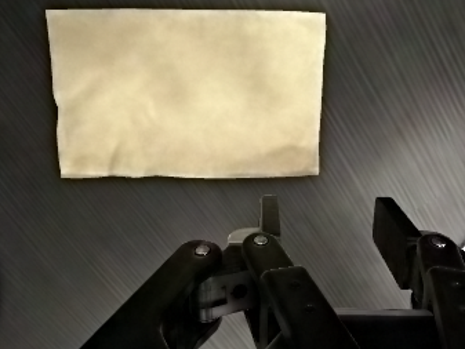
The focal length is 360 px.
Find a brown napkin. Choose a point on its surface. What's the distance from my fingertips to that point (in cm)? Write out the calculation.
Where the fingertips would meet: at (323, 212), depth: about 16.7 cm
Brown napkin: at (257, 95), depth: about 22.8 cm
Ahead = object depth - fingertip depth = 22.8 - 16.7 = 6.1 cm
Right of the fingertips: about -3.1 cm
Down from the fingertips: about -5.9 cm
Total distance = sqrt(ahead^2 + right^2 + down^2) = sqrt(6.1^2 + (-3.1)^2 + (-5.9)^2) = 9.0 cm
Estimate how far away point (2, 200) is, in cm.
24.7
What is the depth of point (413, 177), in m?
0.247
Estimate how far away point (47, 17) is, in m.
0.214
